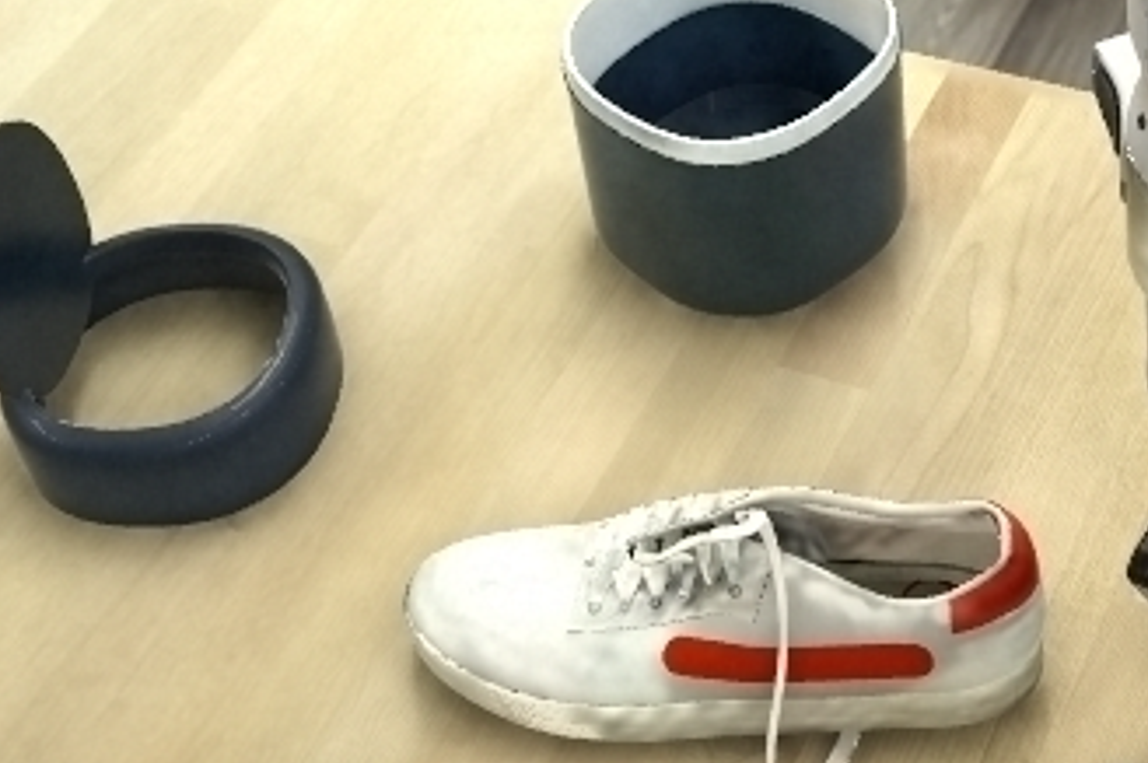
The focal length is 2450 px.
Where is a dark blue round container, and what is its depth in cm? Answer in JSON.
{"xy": [726, 180], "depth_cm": 99.2}
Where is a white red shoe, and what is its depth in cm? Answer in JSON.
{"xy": [943, 631], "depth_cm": 86.6}
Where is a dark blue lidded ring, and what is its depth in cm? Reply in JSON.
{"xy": [33, 243], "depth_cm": 100.8}
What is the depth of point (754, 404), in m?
1.021
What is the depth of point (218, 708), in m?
0.934
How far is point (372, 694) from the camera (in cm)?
93.3
